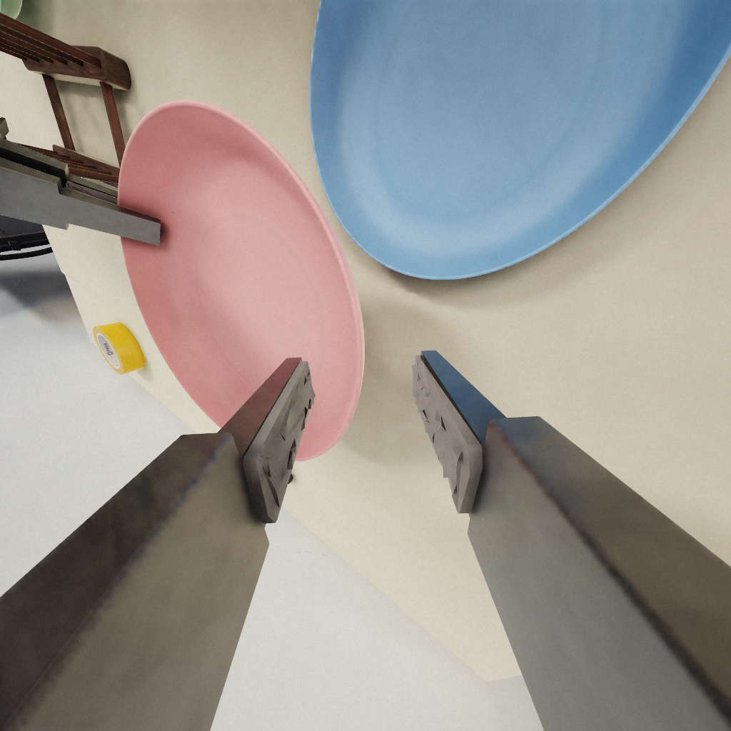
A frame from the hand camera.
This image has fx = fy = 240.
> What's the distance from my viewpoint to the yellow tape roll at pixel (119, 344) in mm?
505 millimeters
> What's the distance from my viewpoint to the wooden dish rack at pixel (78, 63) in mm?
257 millimeters
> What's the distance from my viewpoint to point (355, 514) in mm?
369 millimeters
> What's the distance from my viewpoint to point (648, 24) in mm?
103 millimeters
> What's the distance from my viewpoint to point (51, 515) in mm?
390 millimeters
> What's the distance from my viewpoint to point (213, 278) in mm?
165 millimeters
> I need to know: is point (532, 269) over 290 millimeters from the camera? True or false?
False
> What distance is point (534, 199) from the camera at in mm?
141 millimeters
